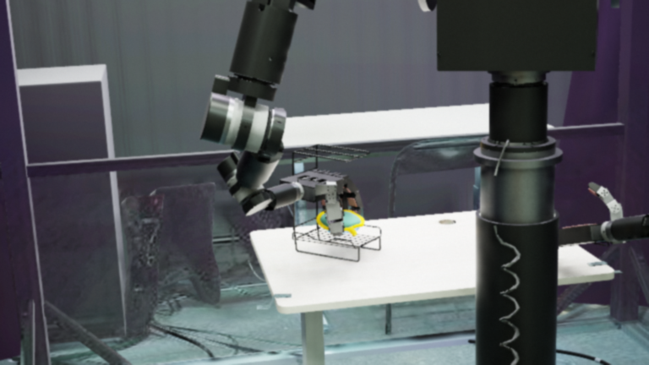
camera to the spot at <254, 139> distance pls
(Unit: metres)

1.9 meters.

Give the depth of the spot at <598, 236> relative to the camera. (Unit: metres)

2.1 meters.

I want to know how far the folding chair at <406, 162> is from the spot at <237, 159>. (Unit: metres)

1.4 meters.

